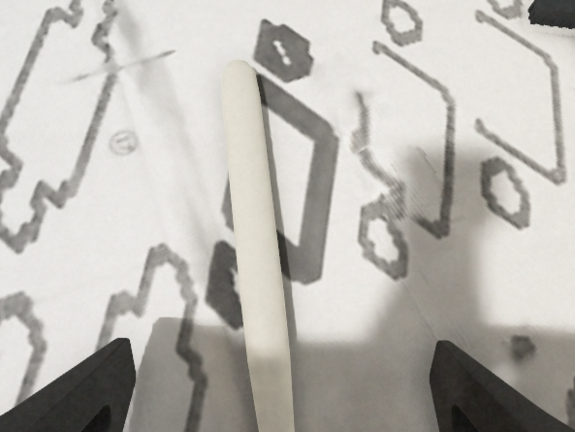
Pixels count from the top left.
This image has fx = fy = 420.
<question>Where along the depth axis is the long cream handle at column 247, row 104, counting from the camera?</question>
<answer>13.1 centimetres</answer>
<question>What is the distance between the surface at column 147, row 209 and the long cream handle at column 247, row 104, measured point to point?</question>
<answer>4.4 centimetres</answer>
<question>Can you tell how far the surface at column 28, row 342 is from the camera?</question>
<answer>11.9 centimetres</answer>
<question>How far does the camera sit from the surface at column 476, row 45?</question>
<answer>15.0 centimetres</answer>
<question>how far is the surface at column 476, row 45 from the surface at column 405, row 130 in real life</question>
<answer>4.6 centimetres</answer>
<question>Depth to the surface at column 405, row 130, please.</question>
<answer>13.9 centimetres</answer>
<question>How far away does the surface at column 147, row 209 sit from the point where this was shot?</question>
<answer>13.1 centimetres</answer>
